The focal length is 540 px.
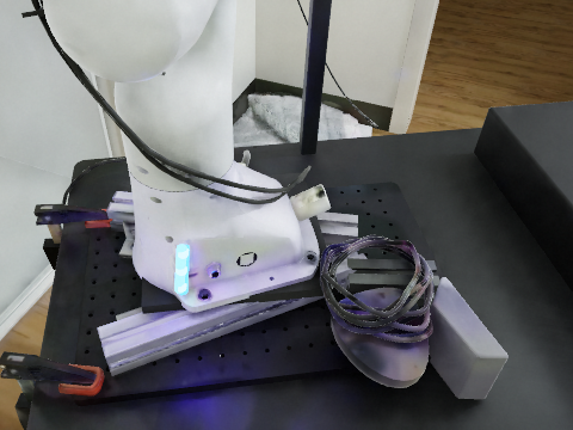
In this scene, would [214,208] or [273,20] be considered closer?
[214,208]

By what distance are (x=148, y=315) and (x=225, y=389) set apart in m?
0.117

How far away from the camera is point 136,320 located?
1.891 ft

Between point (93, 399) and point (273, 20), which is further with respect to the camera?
point (273, 20)

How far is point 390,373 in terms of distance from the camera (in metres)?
0.544

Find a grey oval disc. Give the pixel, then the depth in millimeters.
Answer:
(370,358), 554 millimeters

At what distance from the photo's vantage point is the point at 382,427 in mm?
565

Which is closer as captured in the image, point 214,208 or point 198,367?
point 214,208

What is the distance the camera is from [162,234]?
0.544 m

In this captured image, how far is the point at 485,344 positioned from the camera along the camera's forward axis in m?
0.541

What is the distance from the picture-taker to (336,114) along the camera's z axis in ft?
7.500

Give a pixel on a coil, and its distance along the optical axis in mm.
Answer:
(336, 309), 576 mm

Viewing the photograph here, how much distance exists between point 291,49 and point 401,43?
0.447 m

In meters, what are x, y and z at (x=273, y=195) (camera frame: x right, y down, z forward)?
(-0.015, -0.022, 0.606)

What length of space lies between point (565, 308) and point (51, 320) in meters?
0.634

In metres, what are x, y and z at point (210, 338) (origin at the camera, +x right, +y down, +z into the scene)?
(-0.087, 0.141, 0.607)

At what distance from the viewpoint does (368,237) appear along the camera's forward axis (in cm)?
64.3

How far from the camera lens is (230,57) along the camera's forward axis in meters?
0.488

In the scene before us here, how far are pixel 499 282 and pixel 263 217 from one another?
1.127ft
